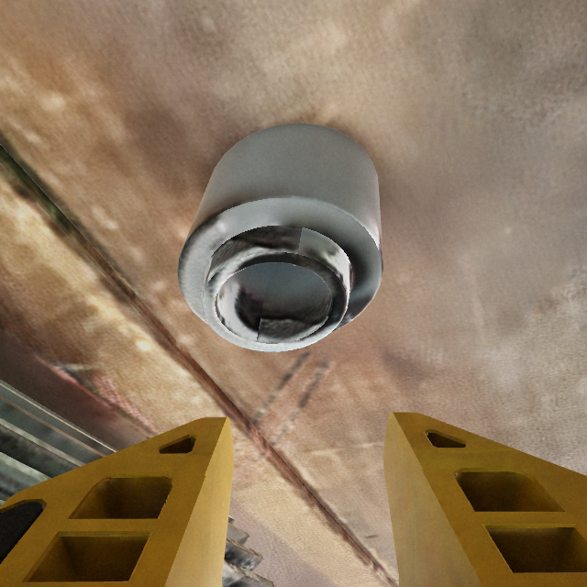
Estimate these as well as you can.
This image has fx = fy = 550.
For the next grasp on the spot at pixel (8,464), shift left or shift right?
left
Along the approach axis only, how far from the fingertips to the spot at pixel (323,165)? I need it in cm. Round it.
11 cm
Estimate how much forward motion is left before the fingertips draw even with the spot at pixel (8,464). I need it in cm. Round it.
7 cm
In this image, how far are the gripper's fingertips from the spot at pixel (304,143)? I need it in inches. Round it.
5 in
